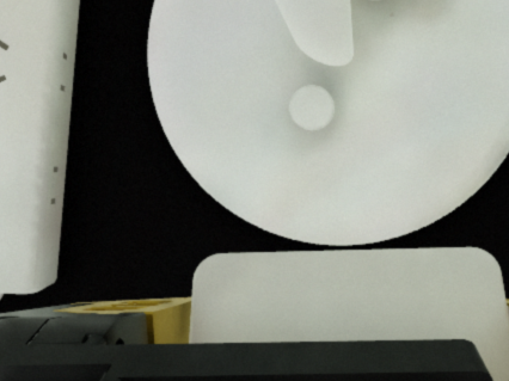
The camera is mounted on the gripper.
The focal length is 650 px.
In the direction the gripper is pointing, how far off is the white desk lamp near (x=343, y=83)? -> ~3.6 in
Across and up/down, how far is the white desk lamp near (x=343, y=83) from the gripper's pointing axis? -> 0.1 in to the right, then 2.3 in up
